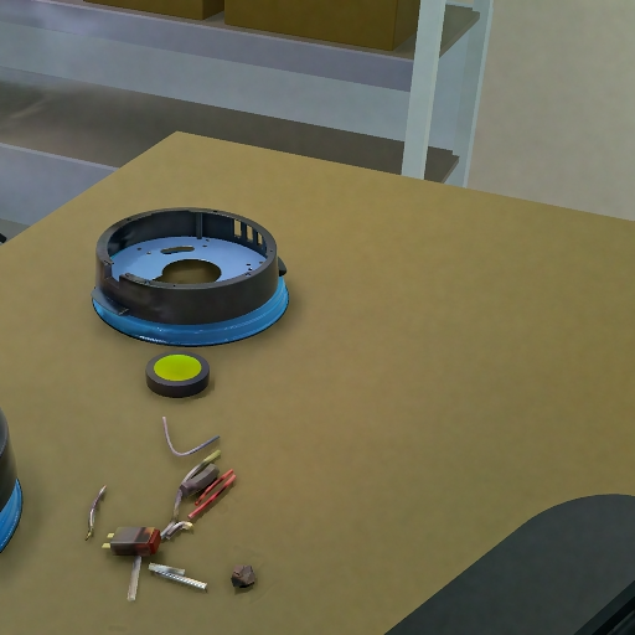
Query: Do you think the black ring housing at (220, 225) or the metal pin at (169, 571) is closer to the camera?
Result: metal pin
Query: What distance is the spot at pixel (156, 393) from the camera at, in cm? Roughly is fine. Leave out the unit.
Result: 103
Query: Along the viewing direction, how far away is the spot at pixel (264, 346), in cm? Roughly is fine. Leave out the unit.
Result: 112
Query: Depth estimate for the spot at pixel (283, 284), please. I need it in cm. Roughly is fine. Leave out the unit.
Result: 122
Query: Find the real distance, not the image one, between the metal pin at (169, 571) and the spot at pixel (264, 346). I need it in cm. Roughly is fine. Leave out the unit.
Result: 37
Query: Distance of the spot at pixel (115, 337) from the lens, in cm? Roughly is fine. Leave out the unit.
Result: 112
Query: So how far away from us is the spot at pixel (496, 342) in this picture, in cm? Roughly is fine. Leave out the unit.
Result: 116
